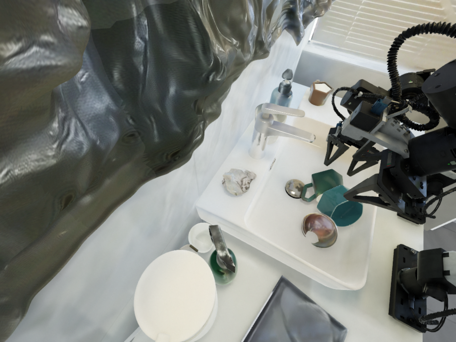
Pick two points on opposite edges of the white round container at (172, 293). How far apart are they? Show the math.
Real span ≈ 12.9 cm
Opposite edges: (135, 293), (216, 293)
Span in pixels = 216 - 135 = 81 px
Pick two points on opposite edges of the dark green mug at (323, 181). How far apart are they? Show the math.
Real span ≈ 13.0 cm
Opposite edges: (301, 197), (338, 172)
Span in pixels = √((338 - 301)² + (197 - 172)²) = 45 px
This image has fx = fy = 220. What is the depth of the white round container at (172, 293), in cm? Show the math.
Depth = focal length · real span / span in pixels = 220 · 12.9 / 81 = 35.0 cm
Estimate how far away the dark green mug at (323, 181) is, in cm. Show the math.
Depth = focal length · real span / span in pixels = 220 · 13.0 / 45 = 63.6 cm
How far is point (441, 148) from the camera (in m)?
0.28
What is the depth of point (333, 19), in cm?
98.6
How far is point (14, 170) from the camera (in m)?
0.11
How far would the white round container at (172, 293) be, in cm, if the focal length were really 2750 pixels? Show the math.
Depth = focal length · real span / span in pixels = 2750 · 12.9 / 81 = 438.0 cm
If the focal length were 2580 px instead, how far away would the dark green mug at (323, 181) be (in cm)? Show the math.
Depth = focal length · real span / span in pixels = 2580 · 13.0 / 45 = 745.3 cm
